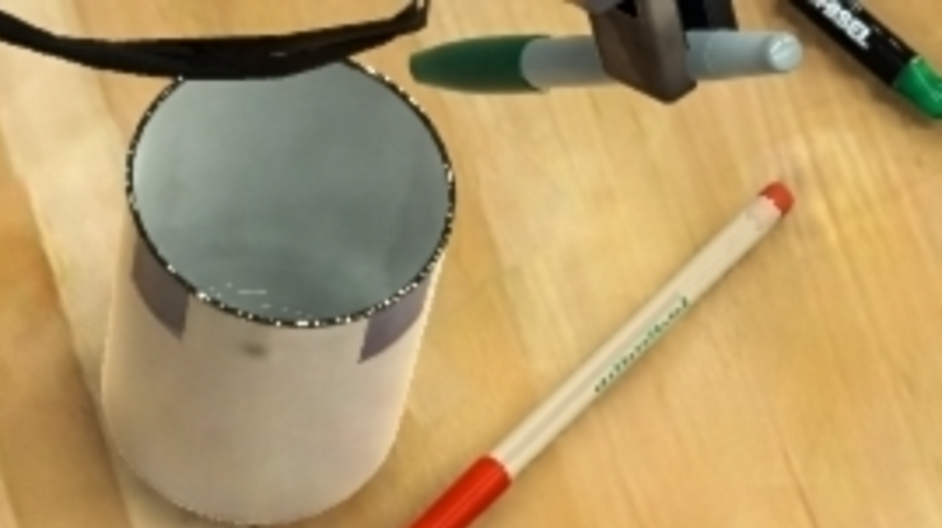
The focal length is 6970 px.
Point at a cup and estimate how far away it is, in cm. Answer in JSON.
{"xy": [260, 323], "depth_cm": 150.8}
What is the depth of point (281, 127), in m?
1.566
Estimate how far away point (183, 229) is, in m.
1.593
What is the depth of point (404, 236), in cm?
157.1
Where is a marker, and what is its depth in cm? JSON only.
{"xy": [747, 47], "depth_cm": 132.5}
